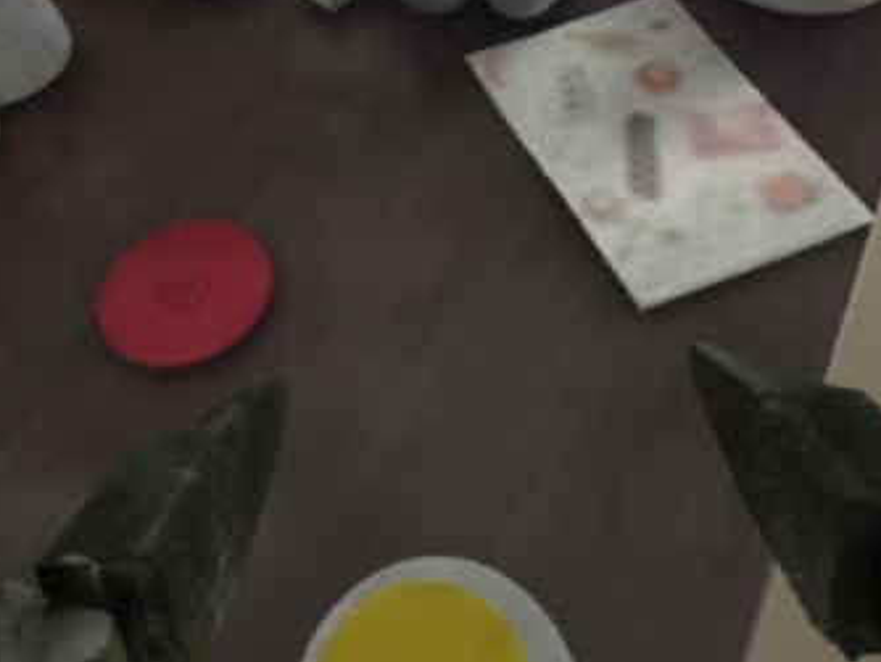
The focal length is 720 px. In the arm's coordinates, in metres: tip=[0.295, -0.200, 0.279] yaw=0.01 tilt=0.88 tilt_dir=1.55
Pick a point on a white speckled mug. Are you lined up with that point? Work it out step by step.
White speckled mug: pixel (1, 54)
Going straight down, the gripper lands at: (485, 560)
Error right in the image: about -0.268 m
Error up in the image: about 0.300 m
Image right, in the arm's axes = (cos(yaw), sin(yaw)) = (cos(0.01), sin(0.01)) = (1.000, 0.010)
Image up, in the arm's axes = (-sin(yaw), cos(yaw)) = (-0.010, 1.000)
Move = error right * image right + error up * image up = -0.268 * (1.000, 0.010) + 0.300 * (-0.010, 1.000) = (-0.271, 0.297) m
New position = tip + move = (0.295, -0.200) + (-0.271, 0.297) = (0.024, 0.097) m
Length of the move = sqrt((-0.271)^2 + 0.297^2) = 0.402 m
Lined up (within 0.02 m)? 0.402 >= 0.02, so no
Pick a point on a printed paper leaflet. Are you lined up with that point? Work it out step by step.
Printed paper leaflet: pixel (594, 104)
Going straight down, the gripper lands at: (485, 560)
Error right in the image: about 0.086 m
Error up in the image: about 0.251 m
Image right, in the arm's axes = (cos(yaw), sin(yaw)) = (cos(0.01), sin(0.01)) = (1.000, 0.010)
Image up, in the arm's axes = (-sin(yaw), cos(yaw)) = (-0.010, 1.000)
Move = error right * image right + error up * image up = 0.086 * (1.000, 0.010) + 0.251 * (-0.010, 1.000) = (0.083, 0.252) m
New position = tip + move = (0.295, -0.200) + (0.083, 0.252) = (0.378, 0.052) m
Length of the move = sqrt(0.083^2 + 0.252^2) = 0.265 m
Lined up (within 0.02 m)? 0.265 >= 0.02, so no
